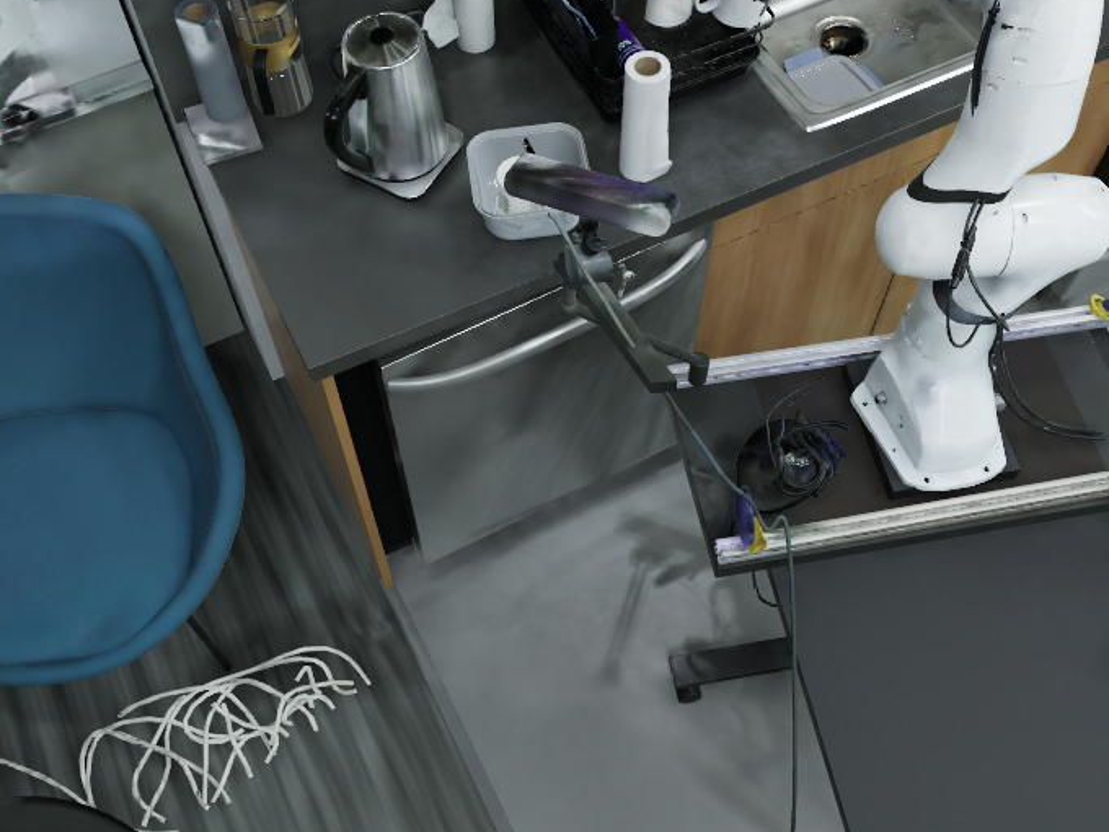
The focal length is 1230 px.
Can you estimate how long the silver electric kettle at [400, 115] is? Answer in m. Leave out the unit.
0.25
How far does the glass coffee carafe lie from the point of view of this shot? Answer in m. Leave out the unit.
1.99
